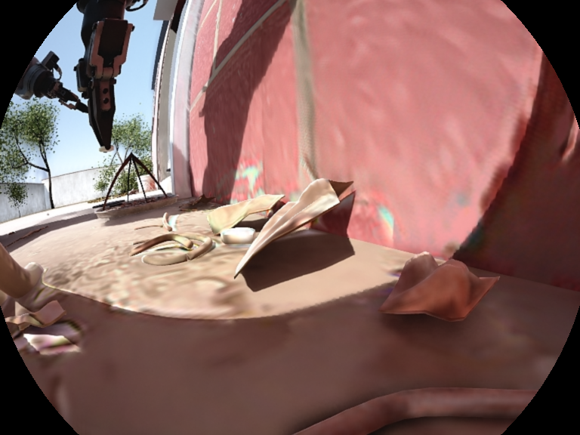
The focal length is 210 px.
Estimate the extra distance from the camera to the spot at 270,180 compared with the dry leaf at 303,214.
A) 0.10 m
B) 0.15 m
A
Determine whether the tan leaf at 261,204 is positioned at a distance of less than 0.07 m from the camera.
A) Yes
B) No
B
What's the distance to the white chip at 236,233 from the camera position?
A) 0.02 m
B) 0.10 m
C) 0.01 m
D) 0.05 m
B
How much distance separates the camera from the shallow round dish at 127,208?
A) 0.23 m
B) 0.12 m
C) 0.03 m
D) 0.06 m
A
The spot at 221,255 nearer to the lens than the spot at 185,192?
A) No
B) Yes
B
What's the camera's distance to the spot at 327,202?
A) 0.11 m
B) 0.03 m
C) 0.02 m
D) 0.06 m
D
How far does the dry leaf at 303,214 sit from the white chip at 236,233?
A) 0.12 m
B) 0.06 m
B
